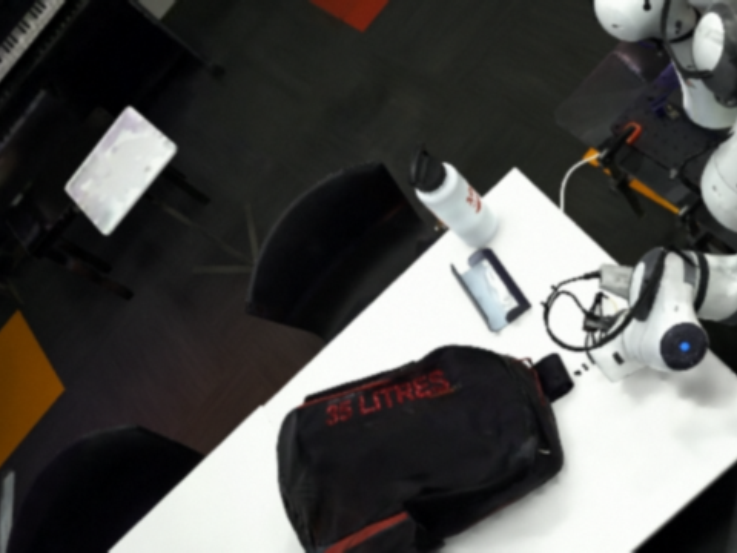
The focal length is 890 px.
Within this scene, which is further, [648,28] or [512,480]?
[512,480]

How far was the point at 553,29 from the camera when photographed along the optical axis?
2.984m

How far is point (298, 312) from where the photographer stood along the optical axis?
7.330 feet

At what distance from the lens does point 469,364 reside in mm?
1606

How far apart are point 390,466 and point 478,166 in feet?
5.076

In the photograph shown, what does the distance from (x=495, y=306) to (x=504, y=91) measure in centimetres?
141.0

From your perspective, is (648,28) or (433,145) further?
(433,145)

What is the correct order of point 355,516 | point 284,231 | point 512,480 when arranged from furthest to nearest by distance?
point 284,231
point 355,516
point 512,480

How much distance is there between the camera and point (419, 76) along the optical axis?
3.241m

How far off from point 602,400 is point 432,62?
1950 millimetres

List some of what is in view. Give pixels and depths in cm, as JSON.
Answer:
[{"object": "glasses case", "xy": [479, 294], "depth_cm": 180.1}, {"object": "white water bottle", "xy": [462, 197], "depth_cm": 172.6}]

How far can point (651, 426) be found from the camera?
150.4 centimetres

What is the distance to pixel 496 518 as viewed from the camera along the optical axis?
1587mm

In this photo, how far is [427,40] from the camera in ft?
10.822

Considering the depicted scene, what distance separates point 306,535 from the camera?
5.346ft

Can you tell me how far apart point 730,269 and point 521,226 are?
600 millimetres

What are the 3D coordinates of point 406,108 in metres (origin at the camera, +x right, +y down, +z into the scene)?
(0.135, -0.604, 3.210)

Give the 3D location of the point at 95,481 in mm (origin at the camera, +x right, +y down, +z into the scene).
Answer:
(-683, 514, 2279)
